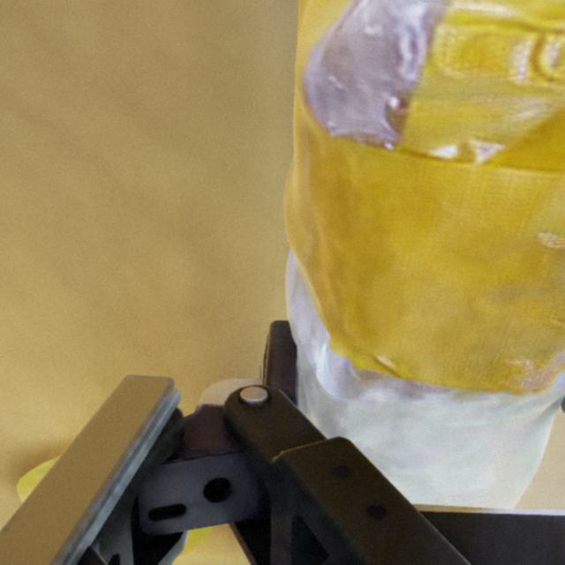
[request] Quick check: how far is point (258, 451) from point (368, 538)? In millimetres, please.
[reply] My estimate is 29 millimetres.
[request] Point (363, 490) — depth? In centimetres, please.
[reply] It's about 8.7 centimetres away.
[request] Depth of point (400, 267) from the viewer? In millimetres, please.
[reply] Point (400, 267) sits about 105 millimetres away.
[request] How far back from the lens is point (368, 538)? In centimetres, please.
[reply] It's roughly 7.9 centimetres from the lens.
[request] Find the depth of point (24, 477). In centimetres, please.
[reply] I'd estimate 34.0 centimetres.
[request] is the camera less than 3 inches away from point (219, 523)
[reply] no
